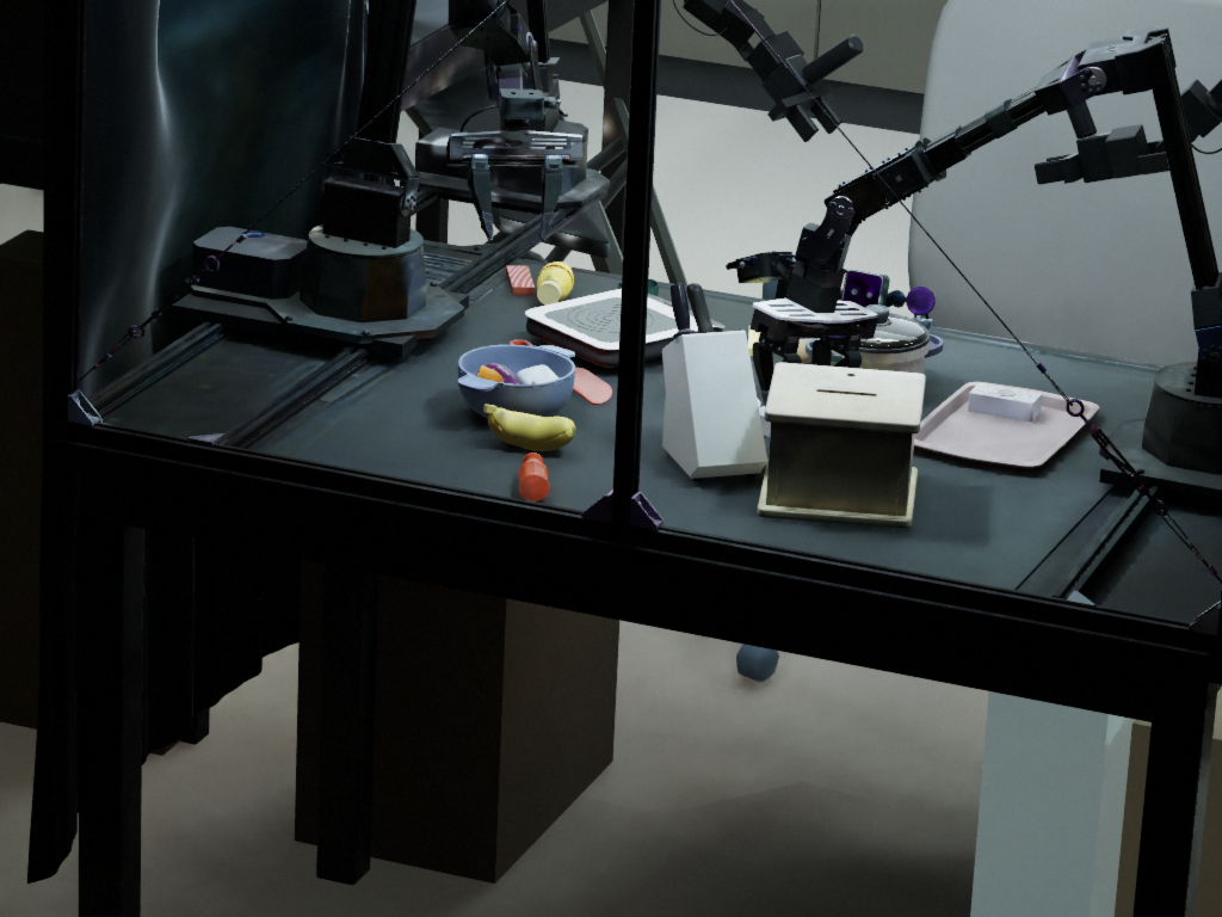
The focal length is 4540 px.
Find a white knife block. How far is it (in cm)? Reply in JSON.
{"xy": [723, 432], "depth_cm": 452.4}
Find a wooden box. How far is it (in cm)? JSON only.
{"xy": [814, 444], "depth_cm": 443.1}
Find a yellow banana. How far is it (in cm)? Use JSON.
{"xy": [534, 435], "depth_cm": 458.1}
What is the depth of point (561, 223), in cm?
529.4
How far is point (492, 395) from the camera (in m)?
4.632
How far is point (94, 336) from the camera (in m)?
4.680
